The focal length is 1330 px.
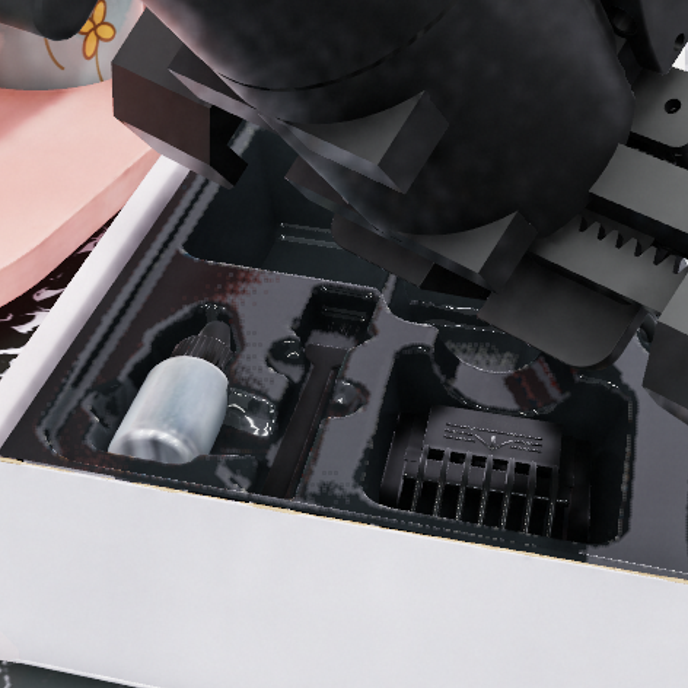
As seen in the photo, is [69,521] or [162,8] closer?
[162,8]

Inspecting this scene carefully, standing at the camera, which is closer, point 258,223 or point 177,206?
point 177,206

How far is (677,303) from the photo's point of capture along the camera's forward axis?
21.8 centimetres

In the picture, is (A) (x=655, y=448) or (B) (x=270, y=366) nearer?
(A) (x=655, y=448)

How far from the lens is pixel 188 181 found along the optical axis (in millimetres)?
385

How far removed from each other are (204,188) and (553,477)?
144 millimetres

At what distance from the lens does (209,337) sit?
319mm

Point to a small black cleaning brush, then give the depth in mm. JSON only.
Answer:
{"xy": [289, 465], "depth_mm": 295}

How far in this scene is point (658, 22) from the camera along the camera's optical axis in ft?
0.75

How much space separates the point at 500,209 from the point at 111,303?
12.7cm

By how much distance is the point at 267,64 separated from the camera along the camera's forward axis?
0.624 feet

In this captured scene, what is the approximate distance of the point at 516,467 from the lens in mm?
312

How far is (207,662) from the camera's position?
0.29 m

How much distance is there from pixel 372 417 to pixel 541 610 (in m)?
0.06

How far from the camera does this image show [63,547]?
0.28m

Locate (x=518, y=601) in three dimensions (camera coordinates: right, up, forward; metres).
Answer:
(0.034, -0.050, 0.261)

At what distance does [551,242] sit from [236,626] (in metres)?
0.10

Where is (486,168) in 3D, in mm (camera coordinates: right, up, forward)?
(23, 28, 220)
